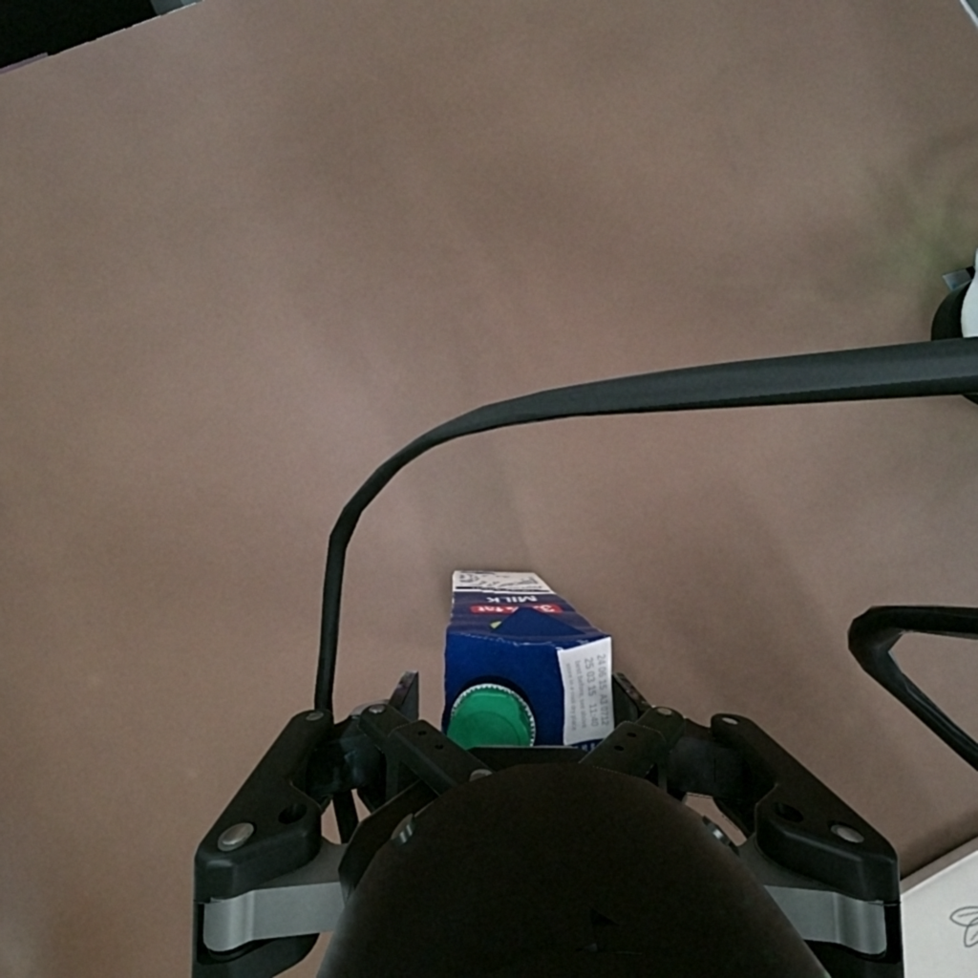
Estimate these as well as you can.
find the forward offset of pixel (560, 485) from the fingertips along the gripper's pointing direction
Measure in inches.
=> around 6.7 inches
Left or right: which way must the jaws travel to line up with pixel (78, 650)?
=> left
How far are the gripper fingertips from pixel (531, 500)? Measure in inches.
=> around 7.8 inches
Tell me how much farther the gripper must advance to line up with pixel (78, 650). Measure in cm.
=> around 16.3 centimeters
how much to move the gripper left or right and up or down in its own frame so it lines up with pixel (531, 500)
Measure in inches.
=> right: 1.2 inches and up: 3.9 inches
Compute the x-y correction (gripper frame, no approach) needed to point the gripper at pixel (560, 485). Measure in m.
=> right: 0.057 meters and up: 0.113 meters
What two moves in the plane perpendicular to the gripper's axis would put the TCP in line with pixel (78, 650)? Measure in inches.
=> left: 14.7 inches and down: 1.4 inches
